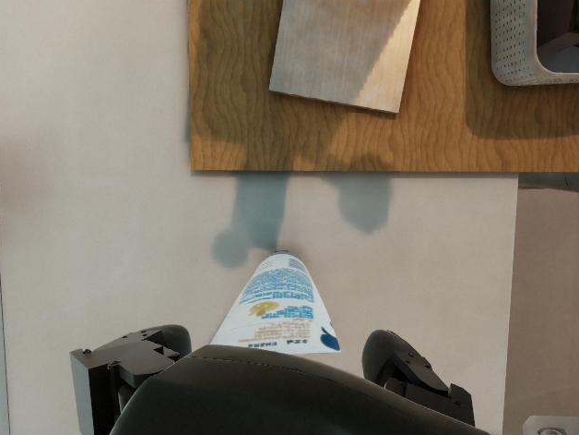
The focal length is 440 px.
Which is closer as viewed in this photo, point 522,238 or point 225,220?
point 225,220

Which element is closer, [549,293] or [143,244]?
[143,244]

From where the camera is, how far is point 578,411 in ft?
3.77

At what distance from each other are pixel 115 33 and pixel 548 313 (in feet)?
3.91

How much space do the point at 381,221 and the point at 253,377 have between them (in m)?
0.26

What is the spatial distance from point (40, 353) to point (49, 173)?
0.14m

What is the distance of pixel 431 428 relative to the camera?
0.08 m

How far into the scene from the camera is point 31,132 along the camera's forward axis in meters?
0.33

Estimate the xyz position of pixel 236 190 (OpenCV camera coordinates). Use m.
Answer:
(-0.040, -0.020, 0.332)

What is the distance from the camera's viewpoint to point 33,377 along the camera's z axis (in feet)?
1.14

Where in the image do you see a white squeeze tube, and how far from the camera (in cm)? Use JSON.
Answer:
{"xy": [278, 304], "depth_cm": 22.1}

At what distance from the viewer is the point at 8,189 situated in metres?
0.33

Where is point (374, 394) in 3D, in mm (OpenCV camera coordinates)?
(18, 37, 91)

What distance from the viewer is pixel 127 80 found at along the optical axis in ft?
1.06

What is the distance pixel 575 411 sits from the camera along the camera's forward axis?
1.15 m

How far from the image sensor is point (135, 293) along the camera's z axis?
34.1cm

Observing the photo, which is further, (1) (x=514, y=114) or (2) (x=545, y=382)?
(2) (x=545, y=382)

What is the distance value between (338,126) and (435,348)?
190mm
